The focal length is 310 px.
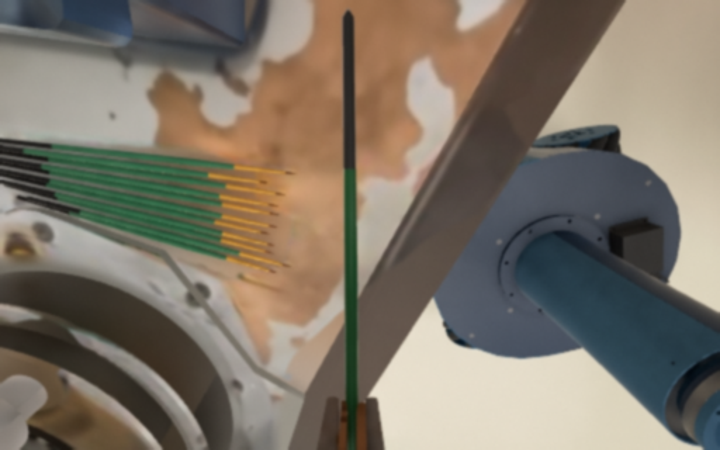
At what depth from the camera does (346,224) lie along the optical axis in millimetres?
84

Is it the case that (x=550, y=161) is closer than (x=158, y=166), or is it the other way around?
(x=158, y=166)

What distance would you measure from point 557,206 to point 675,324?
334mm

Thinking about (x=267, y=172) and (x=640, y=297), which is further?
(x=640, y=297)

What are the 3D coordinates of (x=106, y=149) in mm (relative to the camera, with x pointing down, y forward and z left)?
(-47, 194, 158)

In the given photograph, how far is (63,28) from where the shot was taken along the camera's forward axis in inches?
2.69

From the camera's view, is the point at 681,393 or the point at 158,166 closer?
the point at 158,166

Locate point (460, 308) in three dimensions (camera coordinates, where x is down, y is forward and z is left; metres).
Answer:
(0.206, 0.769, -0.247)

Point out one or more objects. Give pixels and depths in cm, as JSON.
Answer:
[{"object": "green rod", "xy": [350, 390], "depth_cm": 10.0}]

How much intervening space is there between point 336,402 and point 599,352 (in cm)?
55.4

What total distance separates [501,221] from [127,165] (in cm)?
68.6

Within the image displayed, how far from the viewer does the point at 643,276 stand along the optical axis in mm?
503

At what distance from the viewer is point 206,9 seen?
0.127m

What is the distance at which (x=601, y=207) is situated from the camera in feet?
2.268

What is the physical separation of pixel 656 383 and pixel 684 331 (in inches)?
2.92

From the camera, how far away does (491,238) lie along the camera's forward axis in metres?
0.713

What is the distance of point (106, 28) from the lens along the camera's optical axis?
7.5cm

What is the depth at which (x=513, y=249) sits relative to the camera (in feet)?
2.333
